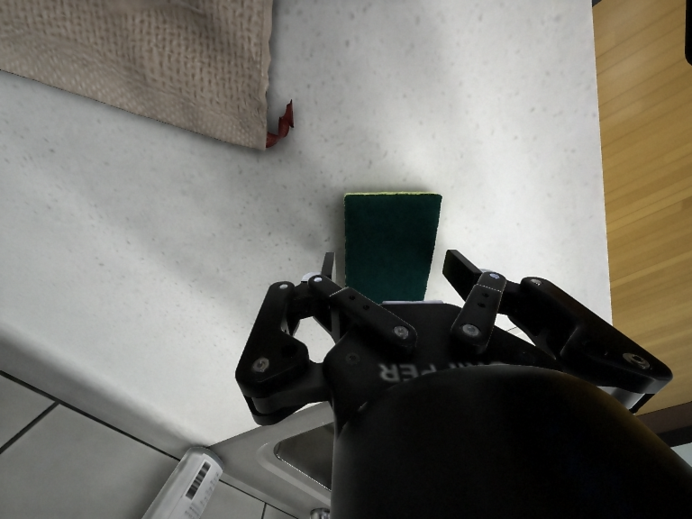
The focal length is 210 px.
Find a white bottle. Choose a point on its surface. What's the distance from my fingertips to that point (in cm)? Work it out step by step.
Where the fingertips would meet: pixel (388, 254), depth ≈ 17.4 cm
White bottle: pixel (198, 469), depth ≈ 29.9 cm
Ahead = object depth - fingertip depth = 29.9 - 17.4 = 12.5 cm
Right of the fingertips ≈ -24.8 cm
Down from the fingertips ≈ 30.9 cm
Straight-line distance = √(ahead² + right² + down²) = √(12.5² + (-24.8)² + 30.9²) = 41.5 cm
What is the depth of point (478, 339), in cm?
7.2
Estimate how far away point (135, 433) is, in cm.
30.8
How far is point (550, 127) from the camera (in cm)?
14.2
